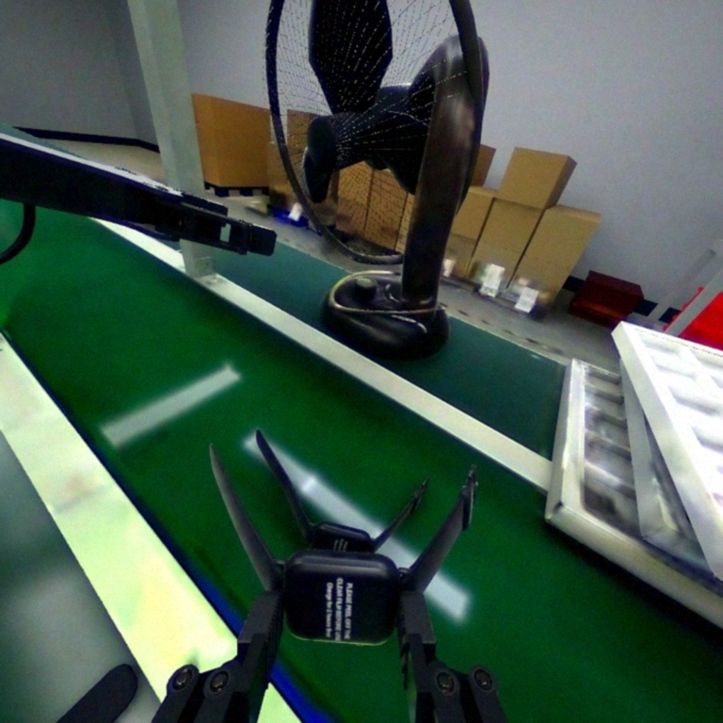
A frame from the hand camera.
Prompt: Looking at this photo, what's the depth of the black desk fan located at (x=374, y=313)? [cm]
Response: 43.6 centimetres

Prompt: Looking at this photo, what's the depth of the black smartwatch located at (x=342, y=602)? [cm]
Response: 10.3 centimetres

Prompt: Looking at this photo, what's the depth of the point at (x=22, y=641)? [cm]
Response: 16.9 centimetres

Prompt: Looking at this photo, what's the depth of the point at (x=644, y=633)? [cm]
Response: 22.1 centimetres

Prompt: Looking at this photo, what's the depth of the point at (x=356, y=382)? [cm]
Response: 39.6 centimetres

